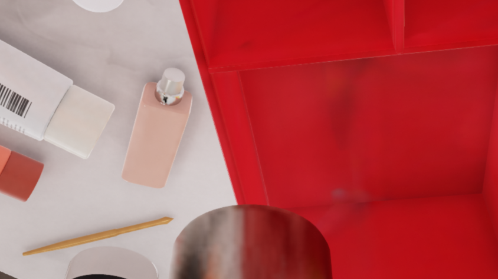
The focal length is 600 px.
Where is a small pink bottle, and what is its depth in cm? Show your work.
Pixel: (150, 146)
Edges: (132, 129), (179, 142)
Size in the image = √((179 − 132)² + (142 − 129)²) = 49 px
Actual size ≈ 3.2 cm
Distance = focal length × actual size / size in the image = 600 × 3.2 / 49 = 39.2 cm
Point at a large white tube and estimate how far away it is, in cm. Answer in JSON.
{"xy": [29, 95], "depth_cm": 36.0}
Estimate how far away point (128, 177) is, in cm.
42.4
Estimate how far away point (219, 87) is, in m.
0.167
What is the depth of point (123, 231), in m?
0.500
